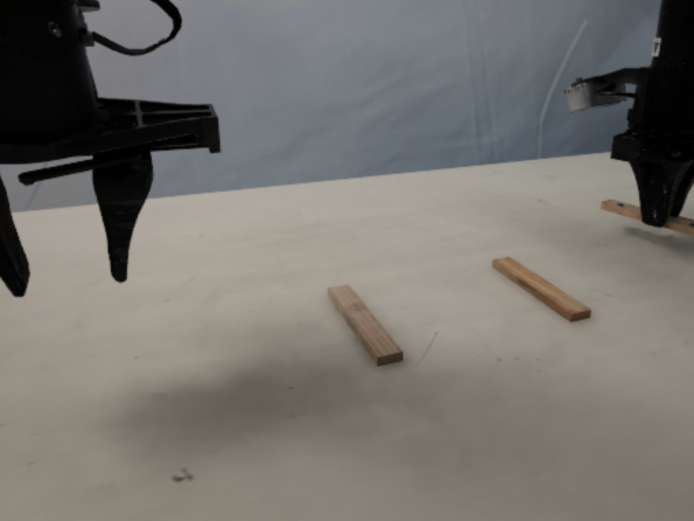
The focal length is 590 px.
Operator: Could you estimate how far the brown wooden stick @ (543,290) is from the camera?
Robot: roughly 0.45m
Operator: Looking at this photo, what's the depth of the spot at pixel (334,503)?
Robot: roughly 0.27m
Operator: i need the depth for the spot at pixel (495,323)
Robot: roughly 0.42m
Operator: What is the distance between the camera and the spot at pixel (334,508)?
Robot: roughly 0.27m
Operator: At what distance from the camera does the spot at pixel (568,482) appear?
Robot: roughly 0.27m
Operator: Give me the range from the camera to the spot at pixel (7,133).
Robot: roughly 0.26m
